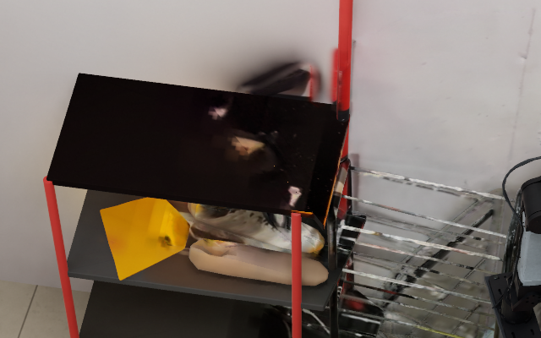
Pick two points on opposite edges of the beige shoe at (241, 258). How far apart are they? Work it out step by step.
True size ≈ 7.7 cm
Endpoints: (238, 277), (244, 244)
Size in the image = √((244 − 238)² + (277 − 244)²) = 34 px
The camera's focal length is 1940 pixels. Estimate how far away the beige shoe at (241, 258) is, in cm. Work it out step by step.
Distance from the camera = focal length × true size / size in the image = 1940 × 7.7 / 34 = 439.4 cm
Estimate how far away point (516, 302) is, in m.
3.955
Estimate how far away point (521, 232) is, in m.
3.800
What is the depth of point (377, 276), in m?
4.405
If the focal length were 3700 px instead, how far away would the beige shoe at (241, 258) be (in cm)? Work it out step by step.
Distance from the camera = focal length × true size / size in the image = 3700 × 7.7 / 34 = 837.9 cm
